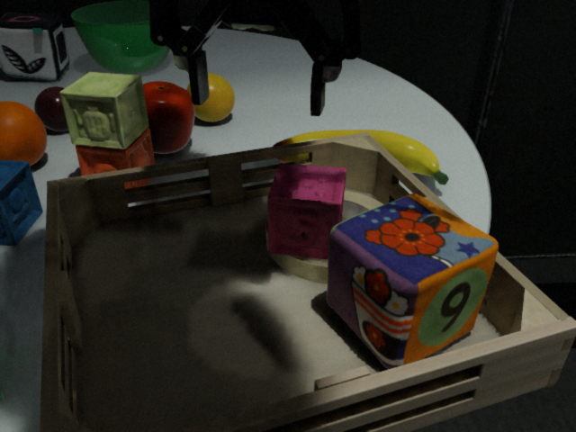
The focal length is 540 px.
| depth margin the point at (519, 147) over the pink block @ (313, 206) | 0.99 meters |
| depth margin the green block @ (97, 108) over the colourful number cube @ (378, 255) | 0.15 meters |
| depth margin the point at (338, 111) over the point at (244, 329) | 0.33 meters |
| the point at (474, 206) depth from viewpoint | 0.52 meters |
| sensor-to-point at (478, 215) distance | 0.51 meters |
